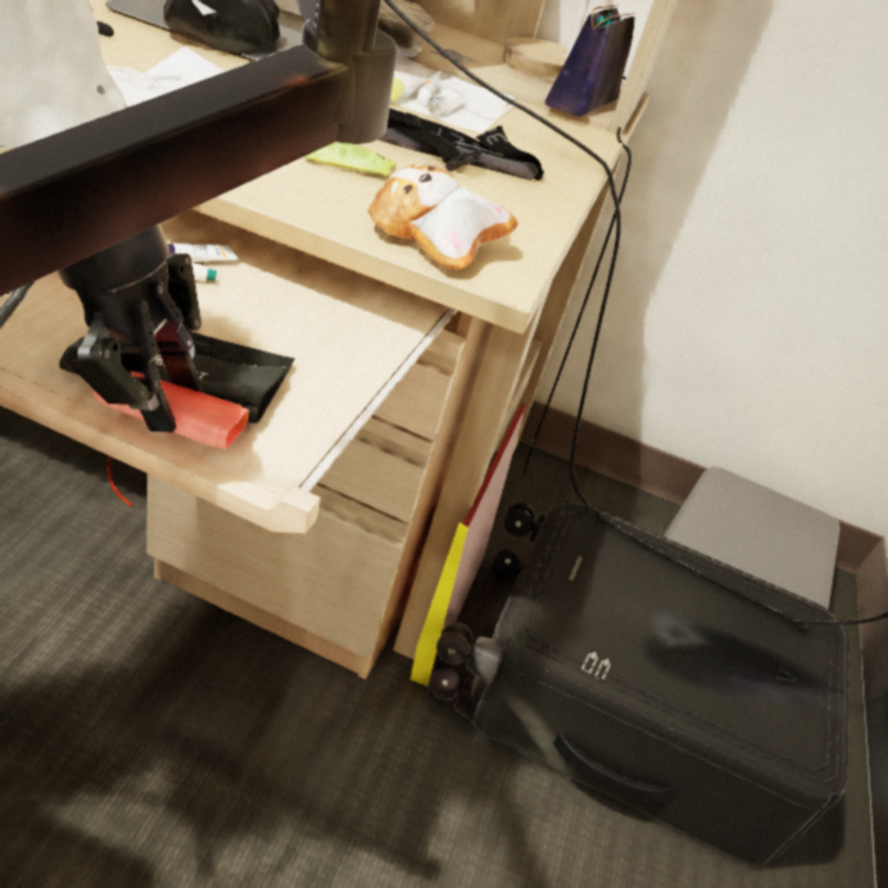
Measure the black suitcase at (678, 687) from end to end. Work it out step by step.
Physical size ≈ 50.6 cm
Endpoints: (506, 603), (847, 770)
Size in the image = √((847 - 506)² + (770 - 603)²) = 380 px
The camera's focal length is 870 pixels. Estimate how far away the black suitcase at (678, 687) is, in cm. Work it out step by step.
Depth = focal length × physical size / size in the image = 870 × 50.6 / 380 = 115.8 cm
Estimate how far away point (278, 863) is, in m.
1.12
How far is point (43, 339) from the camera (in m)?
0.73
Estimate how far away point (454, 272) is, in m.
0.83
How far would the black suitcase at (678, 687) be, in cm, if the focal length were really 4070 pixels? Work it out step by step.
Depth = focal length × physical size / size in the image = 4070 × 50.6 / 380 = 542.0 cm
